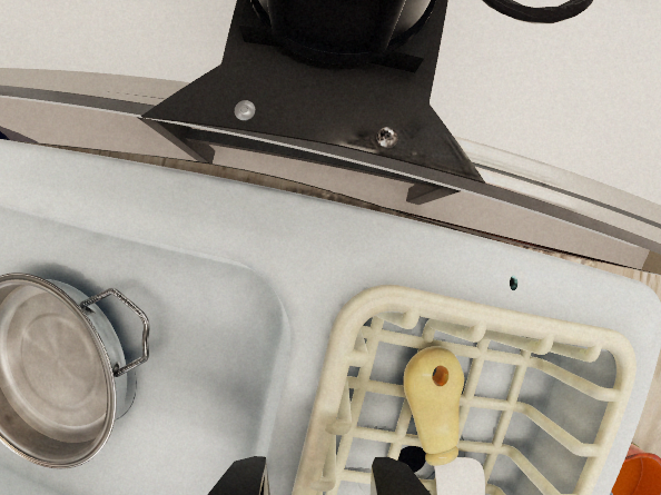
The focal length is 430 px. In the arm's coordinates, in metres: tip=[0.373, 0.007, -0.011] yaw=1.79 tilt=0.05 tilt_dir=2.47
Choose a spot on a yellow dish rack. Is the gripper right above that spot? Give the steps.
Yellow dish rack: pixel (316, 475)
Spot straight below the gripper: (320, 469)
Error right in the image ≈ -0.002 m
Error up in the image ≈ -0.003 m
Image right, in the arm's axes = (cos(yaw), sin(yaw)) = (cos(1.79), sin(1.79)) = (-0.217, 0.976)
Image up, in the arm's axes = (-sin(yaw), cos(yaw)) = (-0.976, -0.217)
Move = error right * image right + error up * image up = -0.002 * (-0.217, 0.976) + (-0.003) * (-0.976, -0.217) = (0.003, -0.001) m
Goal = tip + move = (0.373, 0.007) + (0.003, -0.001) = (0.376, 0.006) m
Distance to move = sqrt(0.003^2 + (-0.001)^2) = 0.003 m
Lined up (within 0.02 m)? 0.003 < 0.02, so yes
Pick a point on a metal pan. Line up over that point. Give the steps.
Metal pan: pixel (69, 398)
Spot straight below the gripper: (320, 469)
Error right in the image ≈ -0.135 m
Error up in the image ≈ -0.006 m, after correcting for the viewing angle (in raw pixels, the point is above the landing spot)
Image right, in the arm's axes = (cos(yaw), sin(yaw)) = (cos(1.79), sin(1.79)) = (-0.217, 0.976)
Image up, in the arm's axes = (-sin(yaw), cos(yaw)) = (-0.976, -0.217)
Move = error right * image right + error up * image up = -0.135 * (-0.217, 0.976) + (-0.006) * (-0.976, -0.217) = (0.035, -0.130) m
Goal = tip + move = (0.373, 0.007) + (0.035, -0.130) = (0.408, -0.123) m
Distance to move = sqrt(0.035^2 + (-0.130)^2) = 0.135 m
Lined up before moving (within 0.02 m)? 0.135 >= 0.02, so no
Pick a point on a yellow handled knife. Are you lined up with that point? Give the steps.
Yellow handled knife: pixel (441, 451)
Spot straight below the gripper: (320, 469)
Error right in the image ≈ 0.056 m
Error up in the image ≈ -0.016 m, after correcting for the viewing angle (in raw pixels, the point is above the landing spot)
Image right, in the arm's axes = (cos(yaw), sin(yaw)) = (cos(1.79), sin(1.79)) = (-0.217, 0.976)
Image up, in the arm's axes = (-sin(yaw), cos(yaw)) = (-0.976, -0.217)
Move = error right * image right + error up * image up = 0.056 * (-0.217, 0.976) + (-0.016) * (-0.976, -0.217) = (0.003, 0.058) m
Goal = tip + move = (0.373, 0.007) + (0.003, 0.058) = (0.376, 0.065) m
Distance to move = sqrt(0.003^2 + 0.058^2) = 0.058 m
Lined up (within 0.02 m)? 0.058 >= 0.02, so no
